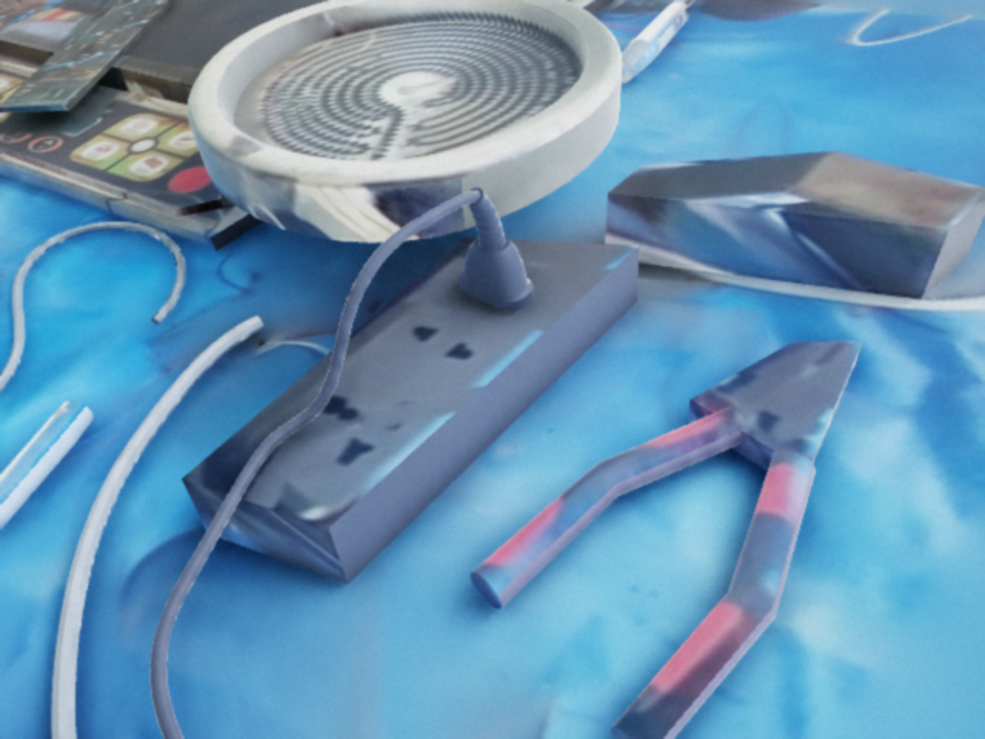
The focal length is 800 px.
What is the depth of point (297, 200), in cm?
30.6
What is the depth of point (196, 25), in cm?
50.7
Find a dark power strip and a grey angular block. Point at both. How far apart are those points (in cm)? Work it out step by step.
Dark power strip: pixel (397, 391), depth ≈ 25.8 cm
Grey angular block: pixel (773, 237), depth ≈ 31.1 cm
Offset in the image plane ≈ 15.1 cm
Depth offset = 31.1 - 25.8 = 5.3 cm
Straight-line distance = √(offset in the image plane² + depth offset²) = √(15.1² + 5.3²) = 16.0 cm
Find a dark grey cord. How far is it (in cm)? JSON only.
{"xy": [343, 328], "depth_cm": 23.6}
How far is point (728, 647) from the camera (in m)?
0.205
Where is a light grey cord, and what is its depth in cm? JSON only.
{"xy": [59, 702], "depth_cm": 21.4}
